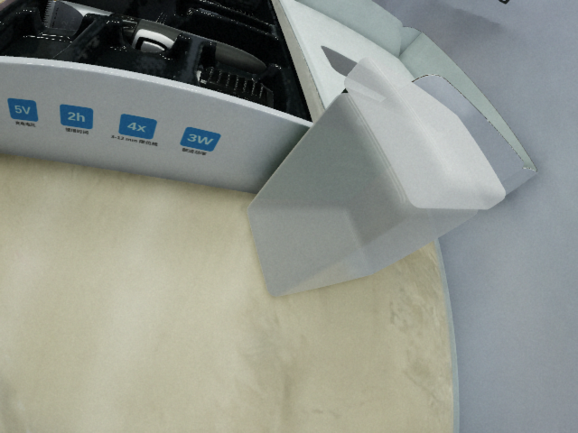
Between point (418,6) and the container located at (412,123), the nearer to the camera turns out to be the container located at (412,123).
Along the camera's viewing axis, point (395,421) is 13 centimetres out.
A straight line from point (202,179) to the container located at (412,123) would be 11 centimetres long.
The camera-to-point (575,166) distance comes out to 16 centimetres.
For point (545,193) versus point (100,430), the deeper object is point (545,193).
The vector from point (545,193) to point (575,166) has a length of 5 centimetres.
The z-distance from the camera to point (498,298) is 21 centimetres.
